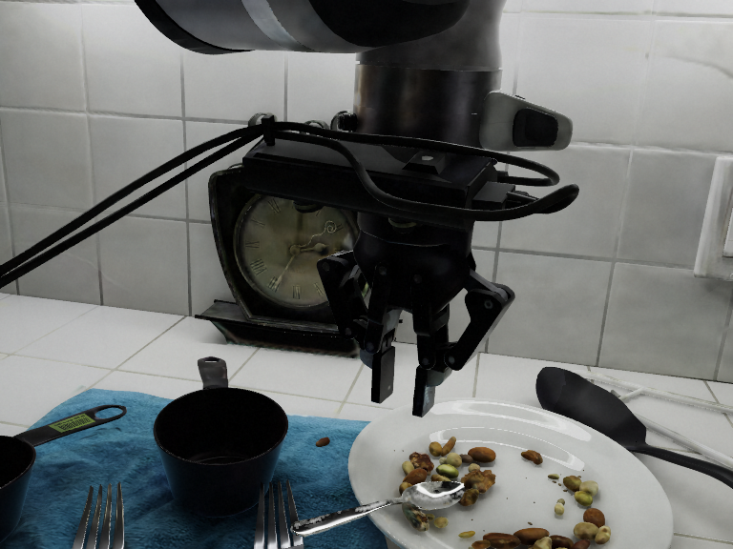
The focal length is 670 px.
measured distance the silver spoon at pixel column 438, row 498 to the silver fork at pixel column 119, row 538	200 mm.
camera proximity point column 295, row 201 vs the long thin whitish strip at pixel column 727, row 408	Point column 295, row 201.
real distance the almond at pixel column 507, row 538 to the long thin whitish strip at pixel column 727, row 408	308 mm.
